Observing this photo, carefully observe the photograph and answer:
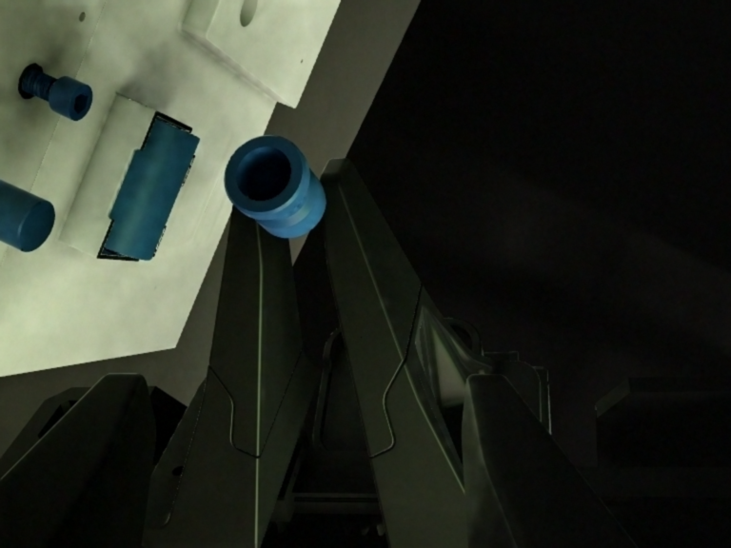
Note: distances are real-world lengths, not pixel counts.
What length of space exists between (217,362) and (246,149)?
0.044 meters

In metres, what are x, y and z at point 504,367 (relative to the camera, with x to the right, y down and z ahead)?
(0.033, 0.022, 0.204)

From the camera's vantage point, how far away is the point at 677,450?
20.9 centimetres

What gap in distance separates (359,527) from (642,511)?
0.062 m

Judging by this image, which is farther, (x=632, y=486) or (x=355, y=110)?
(x=355, y=110)

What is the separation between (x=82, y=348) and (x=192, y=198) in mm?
103

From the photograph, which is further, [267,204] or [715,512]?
[715,512]

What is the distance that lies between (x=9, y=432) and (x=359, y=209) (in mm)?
304

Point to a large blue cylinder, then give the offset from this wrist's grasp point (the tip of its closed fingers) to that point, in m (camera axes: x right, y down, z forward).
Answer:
(148, 192), offset (-0.084, -0.049, 0.258)

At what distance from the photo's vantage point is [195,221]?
0.487 meters

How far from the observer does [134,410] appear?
91mm

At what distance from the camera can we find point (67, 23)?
11.47 inches

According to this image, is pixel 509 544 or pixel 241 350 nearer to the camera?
pixel 509 544

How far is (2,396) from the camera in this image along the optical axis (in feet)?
1.247

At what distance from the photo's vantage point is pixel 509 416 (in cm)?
8.6

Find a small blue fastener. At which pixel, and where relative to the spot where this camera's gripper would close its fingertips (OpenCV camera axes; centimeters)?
(72,97), offset (-8.8, -7.2, 17.8)

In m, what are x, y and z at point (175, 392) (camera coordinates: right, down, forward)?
(-0.131, 0.082, 0.593)

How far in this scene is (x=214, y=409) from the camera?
167 mm

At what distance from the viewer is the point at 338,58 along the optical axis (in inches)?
24.71
